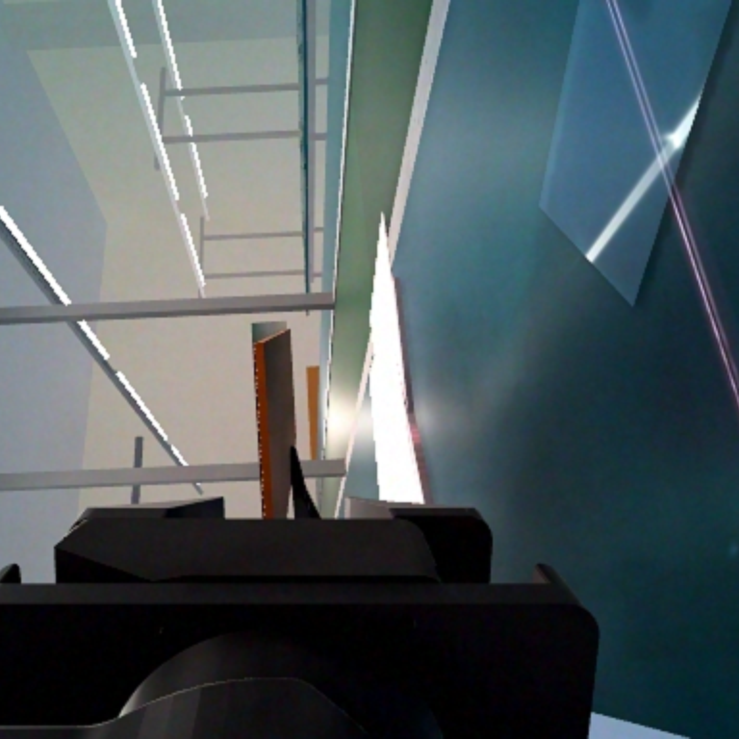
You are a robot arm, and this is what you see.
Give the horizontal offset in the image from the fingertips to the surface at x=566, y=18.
112 mm to the right

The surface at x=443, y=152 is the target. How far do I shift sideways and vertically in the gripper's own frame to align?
113 mm to the right, 148 mm up

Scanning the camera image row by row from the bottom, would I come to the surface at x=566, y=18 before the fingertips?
no

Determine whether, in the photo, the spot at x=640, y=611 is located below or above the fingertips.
below

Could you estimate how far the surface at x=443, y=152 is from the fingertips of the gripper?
352 mm

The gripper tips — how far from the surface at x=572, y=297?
150 mm

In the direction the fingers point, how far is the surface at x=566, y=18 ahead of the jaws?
86 mm

